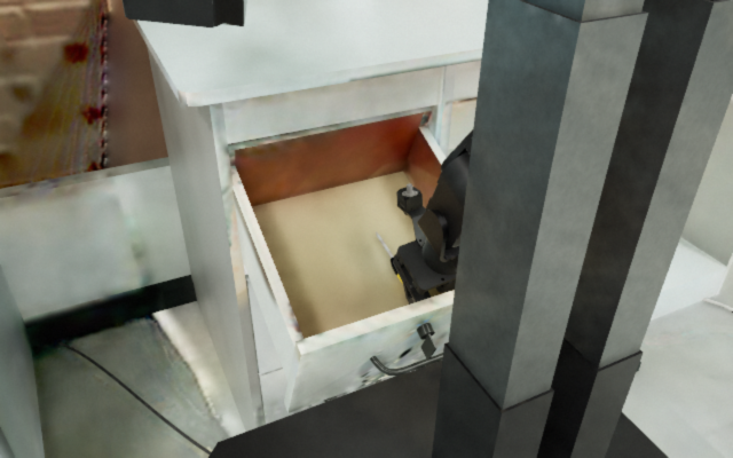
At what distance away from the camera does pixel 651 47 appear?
1.231ft

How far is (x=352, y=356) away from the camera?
677 mm

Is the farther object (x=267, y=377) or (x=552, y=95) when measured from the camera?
(x=267, y=377)

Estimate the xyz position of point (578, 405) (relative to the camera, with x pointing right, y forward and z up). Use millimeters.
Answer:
(181, 523, -151)

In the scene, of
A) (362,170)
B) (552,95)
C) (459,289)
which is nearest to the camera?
(552,95)

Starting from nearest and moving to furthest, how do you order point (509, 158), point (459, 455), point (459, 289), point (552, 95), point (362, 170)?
point (552, 95), point (509, 158), point (459, 289), point (459, 455), point (362, 170)

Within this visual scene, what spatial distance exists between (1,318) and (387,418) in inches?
27.03

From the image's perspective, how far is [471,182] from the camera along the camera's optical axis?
0.421 m

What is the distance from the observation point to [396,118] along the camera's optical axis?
830 millimetres

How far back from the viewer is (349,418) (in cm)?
87.8

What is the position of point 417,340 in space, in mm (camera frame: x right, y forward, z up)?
(61, 729, -133)

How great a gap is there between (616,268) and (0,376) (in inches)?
34.45

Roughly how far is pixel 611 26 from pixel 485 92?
3.54 inches

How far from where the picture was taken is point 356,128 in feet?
2.666

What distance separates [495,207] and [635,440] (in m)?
0.617

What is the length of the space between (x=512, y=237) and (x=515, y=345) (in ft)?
0.262

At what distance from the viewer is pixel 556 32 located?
0.314m

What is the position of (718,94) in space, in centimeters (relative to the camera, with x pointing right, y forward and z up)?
(21.7, 37.7, 8.3)

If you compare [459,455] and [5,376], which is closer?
[459,455]

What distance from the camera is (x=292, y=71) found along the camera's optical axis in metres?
0.676

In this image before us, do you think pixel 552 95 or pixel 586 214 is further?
pixel 586 214

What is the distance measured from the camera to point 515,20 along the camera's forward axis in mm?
340

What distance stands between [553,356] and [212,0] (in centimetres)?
35.9
